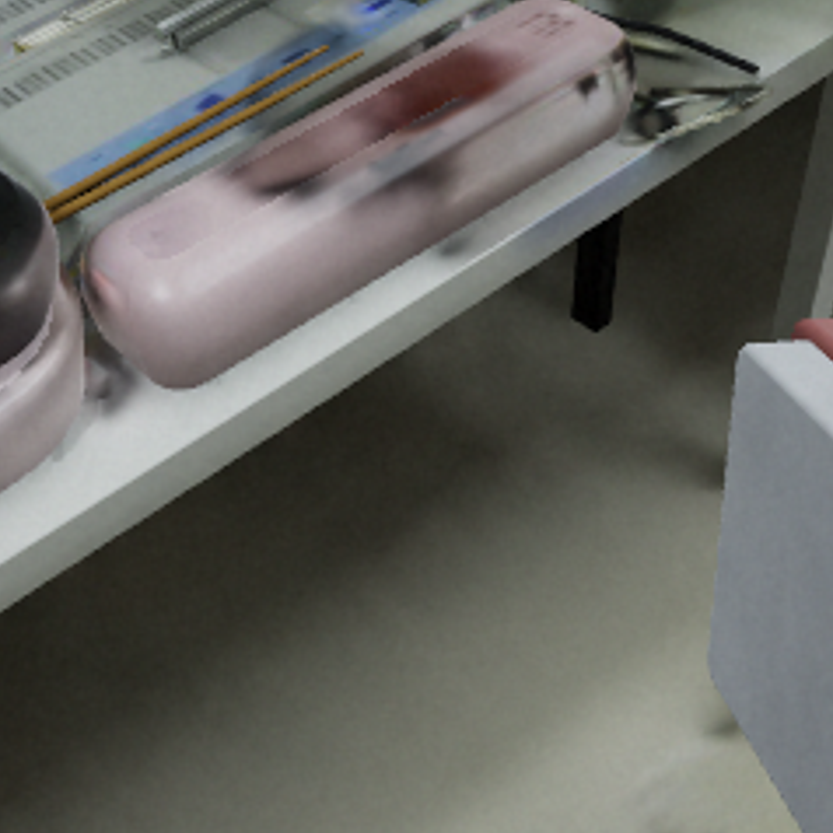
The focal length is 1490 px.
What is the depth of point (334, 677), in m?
1.433
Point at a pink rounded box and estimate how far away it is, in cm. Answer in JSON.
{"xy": [302, 225], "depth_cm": 74.1}
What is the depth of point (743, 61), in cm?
86.4
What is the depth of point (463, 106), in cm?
78.5
